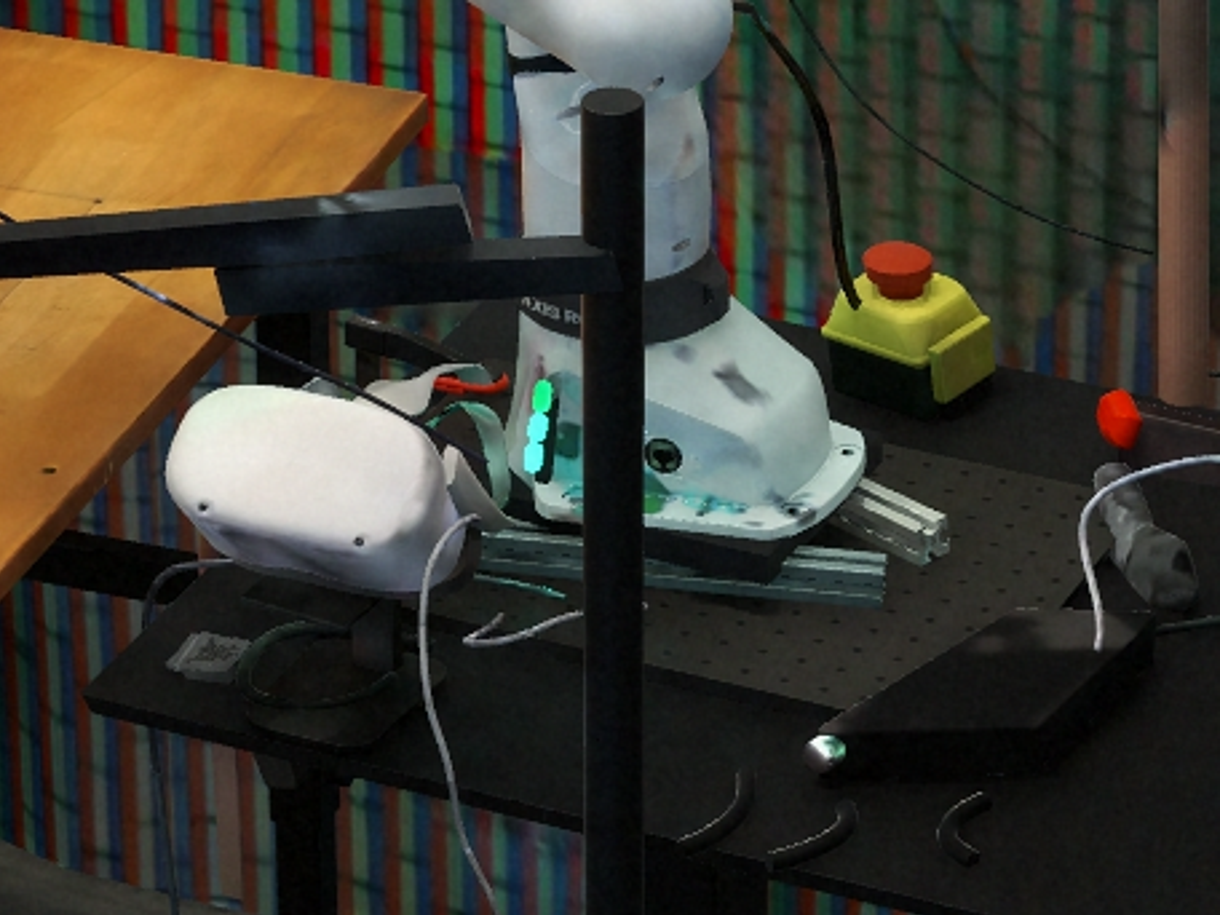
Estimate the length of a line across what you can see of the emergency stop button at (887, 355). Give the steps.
Actual size ≈ 10.1 cm
Edges: (848, 395), (960, 283)
Apparent size = √((960 - 848)² + (395 - 283)²) = 158 px
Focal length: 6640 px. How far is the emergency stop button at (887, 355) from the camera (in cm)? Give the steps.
Distance = focal length · actual size / apparent size = 6640 · 10.1 / 158 = 424.5 cm
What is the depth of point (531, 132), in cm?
397.0
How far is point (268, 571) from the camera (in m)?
3.861
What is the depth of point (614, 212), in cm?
352.6
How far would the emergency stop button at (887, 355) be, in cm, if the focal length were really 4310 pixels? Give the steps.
Distance = focal length · actual size / apparent size = 4310 · 10.1 / 158 = 275.5 cm
